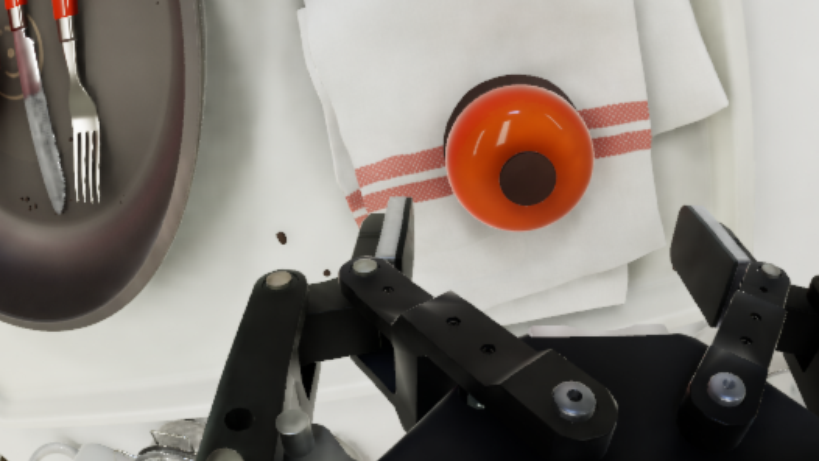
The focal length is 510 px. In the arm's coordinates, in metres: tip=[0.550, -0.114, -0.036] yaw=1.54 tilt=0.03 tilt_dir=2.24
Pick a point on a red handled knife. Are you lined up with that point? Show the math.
Red handled knife: at (52, 159)
Going straight down, the gripper lands at: (528, 172)
Error right in the image ≈ -0.263 m
Error up in the image ≈ -0.006 m, after correcting for the viewing angle (in raw pixels, the point is above the landing spot)
Image right, in the arm's axes = (cos(yaw), sin(yaw)) = (cos(1.54), sin(1.54)) = (0.031, 1.000)
Image up, in the arm's axes = (-sin(yaw), cos(yaw)) = (-1.000, 0.031)
Move = error right * image right + error up * image up = -0.263 * (0.031, 1.000) + (-0.006) * (-1.000, 0.031) = (-0.002, -0.263) m
Goal = tip + move = (0.550, -0.114) + (-0.002, -0.263) = (0.548, -0.377) m
Length of the move = sqrt((-0.002)^2 + (-0.263)^2) = 0.263 m
Lined up (within 0.02 m)? 0.263 >= 0.02, so no
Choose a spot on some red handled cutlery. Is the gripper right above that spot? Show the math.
Red handled cutlery: at (67, 28)
Going straight down, the gripper lands at: (528, 172)
Error right in the image ≈ -0.228 m
Error up in the image ≈ 0.068 m
Image right, in the arm's axes = (cos(yaw), sin(yaw)) = (cos(1.54), sin(1.54)) = (0.031, 1.000)
Image up, in the arm's axes = (-sin(yaw), cos(yaw)) = (-1.000, 0.031)
Move = error right * image right + error up * image up = -0.228 * (0.031, 1.000) + 0.068 * (-1.000, 0.031) = (-0.075, -0.226) m
Goal = tip + move = (0.550, -0.114) + (-0.075, -0.226) = (0.475, -0.340) m
Length of the move = sqrt((-0.075)^2 + (-0.226)^2) = 0.238 m
Lined up (within 0.02 m)? 0.238 >= 0.02, so no
